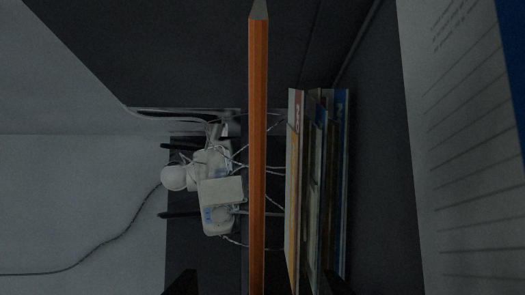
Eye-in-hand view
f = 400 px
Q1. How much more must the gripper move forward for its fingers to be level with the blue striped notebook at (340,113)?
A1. 37.9 cm

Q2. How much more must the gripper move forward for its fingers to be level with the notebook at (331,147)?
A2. 34.6 cm

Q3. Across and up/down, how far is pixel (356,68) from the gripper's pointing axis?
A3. right by 11.2 cm / down by 3.9 cm

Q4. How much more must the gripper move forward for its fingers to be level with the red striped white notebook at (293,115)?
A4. 42.1 cm

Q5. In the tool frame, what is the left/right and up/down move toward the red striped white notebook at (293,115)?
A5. right by 4.3 cm / down by 10.9 cm

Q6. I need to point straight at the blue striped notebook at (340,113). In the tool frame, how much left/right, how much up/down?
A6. right by 9.6 cm / down by 9.2 cm

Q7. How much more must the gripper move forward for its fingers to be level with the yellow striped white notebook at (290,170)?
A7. 38.3 cm

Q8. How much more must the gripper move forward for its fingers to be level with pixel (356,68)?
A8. 38.7 cm

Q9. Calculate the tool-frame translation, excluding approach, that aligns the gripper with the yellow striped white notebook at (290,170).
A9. right by 3.9 cm / down by 17.2 cm

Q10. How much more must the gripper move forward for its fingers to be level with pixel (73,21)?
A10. 38.2 cm

